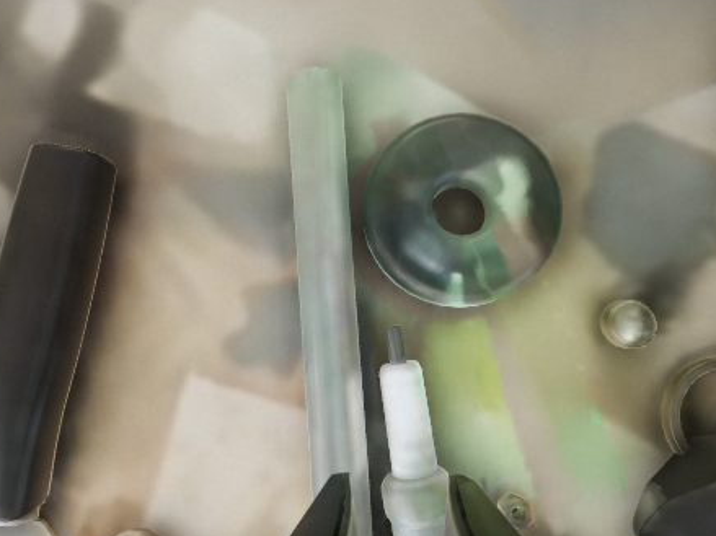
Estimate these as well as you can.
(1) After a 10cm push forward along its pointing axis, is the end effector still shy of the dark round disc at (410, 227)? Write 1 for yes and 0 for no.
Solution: 0
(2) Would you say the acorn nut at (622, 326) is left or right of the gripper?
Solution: I'd say right.
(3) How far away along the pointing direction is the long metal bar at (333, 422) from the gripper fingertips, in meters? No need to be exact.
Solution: 0.03m in the pointing direction.
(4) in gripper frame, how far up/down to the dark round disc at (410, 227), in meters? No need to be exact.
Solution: The up/down move of the end effector in its own frame that lines it up with the dark round disc at (410, 227) is 0.04m up.
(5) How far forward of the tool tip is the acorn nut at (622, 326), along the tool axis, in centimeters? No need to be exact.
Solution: 4cm ahead.
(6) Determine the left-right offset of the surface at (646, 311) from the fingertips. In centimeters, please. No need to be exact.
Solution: 6cm right to line up with the surface at (646, 311).
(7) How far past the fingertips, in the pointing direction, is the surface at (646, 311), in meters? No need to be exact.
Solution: 0.04m ahead.
